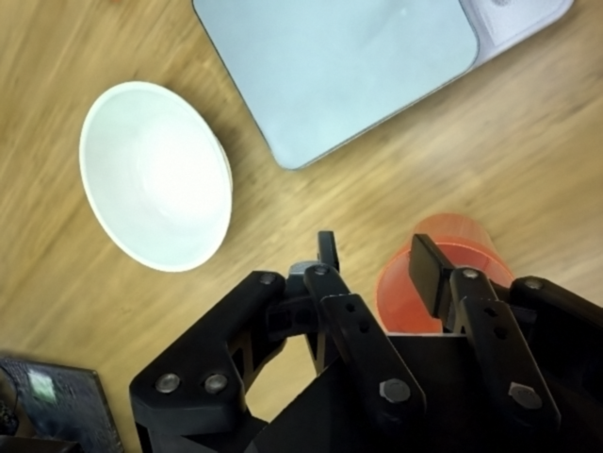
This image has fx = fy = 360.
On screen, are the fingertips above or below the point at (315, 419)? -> Above
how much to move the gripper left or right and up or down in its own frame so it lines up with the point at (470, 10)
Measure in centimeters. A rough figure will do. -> 6 cm to the right, 11 cm up
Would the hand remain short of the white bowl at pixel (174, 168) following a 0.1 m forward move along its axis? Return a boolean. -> True
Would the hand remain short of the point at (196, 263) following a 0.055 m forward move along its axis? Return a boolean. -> True
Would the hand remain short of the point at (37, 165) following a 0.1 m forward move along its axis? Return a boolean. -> True
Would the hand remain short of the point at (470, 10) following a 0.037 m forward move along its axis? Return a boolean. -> True
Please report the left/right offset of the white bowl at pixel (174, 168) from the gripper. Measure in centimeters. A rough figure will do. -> 16 cm to the left
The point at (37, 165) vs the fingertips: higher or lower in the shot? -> Higher
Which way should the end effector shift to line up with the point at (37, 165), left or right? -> Left
